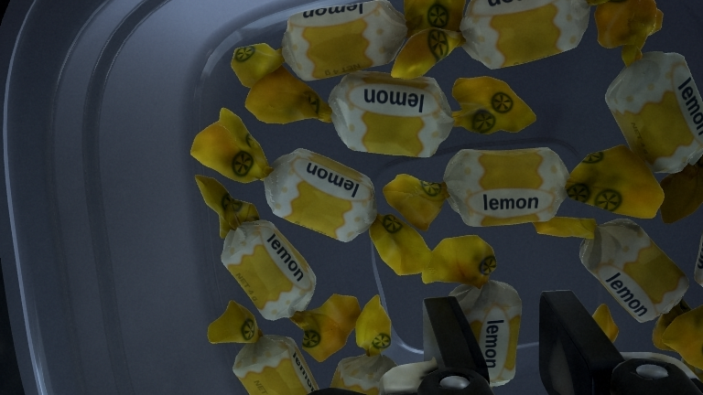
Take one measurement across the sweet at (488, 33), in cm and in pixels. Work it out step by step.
Actual span ≈ 3.8 cm
Edge pixels: (404, 43), (588, 22)
Span in pixels = sqrt((588 - 404)^2 + (43 - 22)^2) = 185 px
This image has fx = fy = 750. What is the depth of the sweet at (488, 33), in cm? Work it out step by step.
Distance = focal length * actual span / span in pixels = 750 * 3.8 / 185 = 15.4 cm
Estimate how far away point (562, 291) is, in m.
0.165
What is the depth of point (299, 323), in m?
0.176
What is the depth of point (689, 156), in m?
0.156
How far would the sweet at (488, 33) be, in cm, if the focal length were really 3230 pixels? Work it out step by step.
Distance = focal length * actual span / span in pixels = 3230 * 3.8 / 185 = 66.3 cm
